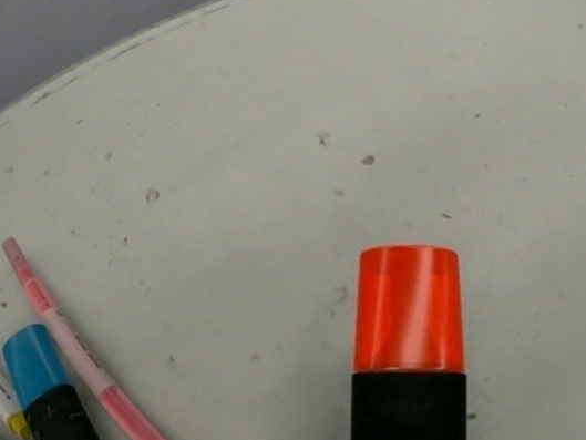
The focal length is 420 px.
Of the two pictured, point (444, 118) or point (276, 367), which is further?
point (444, 118)

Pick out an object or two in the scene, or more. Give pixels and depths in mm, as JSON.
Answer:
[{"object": "blue highlighter cap", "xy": [26, 359], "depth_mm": 145}, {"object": "black highlighter pen", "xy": [409, 419], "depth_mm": 82}, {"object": "orange highlighter cap", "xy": [400, 331], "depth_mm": 91}, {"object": "thin pink pen", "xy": [98, 381], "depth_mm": 147}]

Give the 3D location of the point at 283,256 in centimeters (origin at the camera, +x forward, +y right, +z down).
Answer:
(17.9, -0.4, 1.5)

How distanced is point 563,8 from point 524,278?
28.4 centimetres

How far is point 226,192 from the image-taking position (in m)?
0.201

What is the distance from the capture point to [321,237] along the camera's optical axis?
18.2cm

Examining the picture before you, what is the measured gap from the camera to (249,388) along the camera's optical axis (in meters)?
0.151

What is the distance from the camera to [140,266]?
0.184 metres

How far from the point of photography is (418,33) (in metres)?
0.262

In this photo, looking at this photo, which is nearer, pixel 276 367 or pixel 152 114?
pixel 276 367

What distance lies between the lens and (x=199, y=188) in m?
0.204

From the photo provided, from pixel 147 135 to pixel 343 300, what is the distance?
14.5 cm

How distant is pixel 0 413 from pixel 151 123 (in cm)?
17.0

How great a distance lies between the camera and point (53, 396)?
138 mm

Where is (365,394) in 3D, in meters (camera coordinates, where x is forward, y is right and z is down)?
(0.088, 0.015, 0.039)

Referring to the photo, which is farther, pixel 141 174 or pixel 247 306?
pixel 141 174

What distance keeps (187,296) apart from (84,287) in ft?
0.177

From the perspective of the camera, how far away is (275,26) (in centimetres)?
27.9
